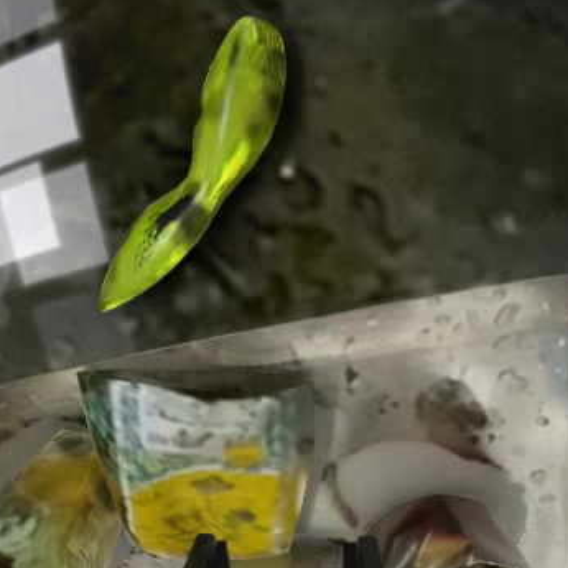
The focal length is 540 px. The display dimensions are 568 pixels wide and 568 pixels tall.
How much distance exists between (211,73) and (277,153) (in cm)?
2.2

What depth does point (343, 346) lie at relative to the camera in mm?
242

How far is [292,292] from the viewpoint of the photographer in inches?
4.50

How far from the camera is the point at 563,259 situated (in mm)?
110

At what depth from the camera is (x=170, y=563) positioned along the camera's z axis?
0.281 metres

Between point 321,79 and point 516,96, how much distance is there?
4.0 cm

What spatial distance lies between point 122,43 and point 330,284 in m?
0.068

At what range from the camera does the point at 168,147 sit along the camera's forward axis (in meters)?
0.108

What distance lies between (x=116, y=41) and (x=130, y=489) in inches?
7.73

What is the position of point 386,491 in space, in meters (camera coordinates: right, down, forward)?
(0.053, 0.108, 0.264)

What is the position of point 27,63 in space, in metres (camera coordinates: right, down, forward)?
(-0.056, -0.050, 0.104)

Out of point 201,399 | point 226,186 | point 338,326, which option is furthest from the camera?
point 338,326

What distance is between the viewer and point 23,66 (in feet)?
0.343

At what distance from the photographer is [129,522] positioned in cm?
24.0

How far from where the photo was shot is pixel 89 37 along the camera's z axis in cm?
10.3

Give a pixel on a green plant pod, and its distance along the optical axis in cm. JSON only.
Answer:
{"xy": [180, 216], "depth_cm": 10.0}

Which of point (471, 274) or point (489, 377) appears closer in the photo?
point (471, 274)
